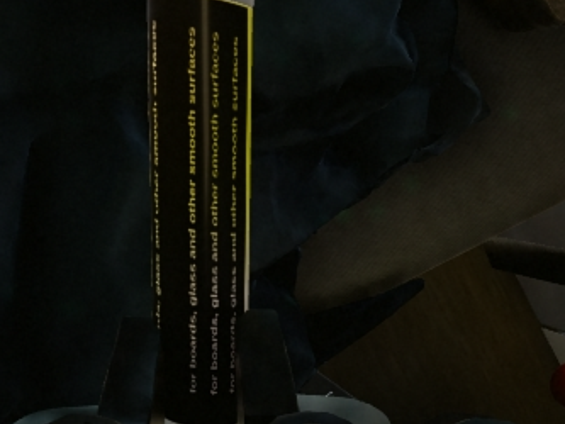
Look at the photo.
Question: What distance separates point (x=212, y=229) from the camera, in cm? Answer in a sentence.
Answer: The camera is separated from point (x=212, y=229) by 13.5 centimetres.

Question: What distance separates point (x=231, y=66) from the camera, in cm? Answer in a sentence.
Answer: The camera is separated from point (x=231, y=66) by 13.1 centimetres.

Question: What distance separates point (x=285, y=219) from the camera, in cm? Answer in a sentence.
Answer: The camera is separated from point (x=285, y=219) by 22.2 centimetres.

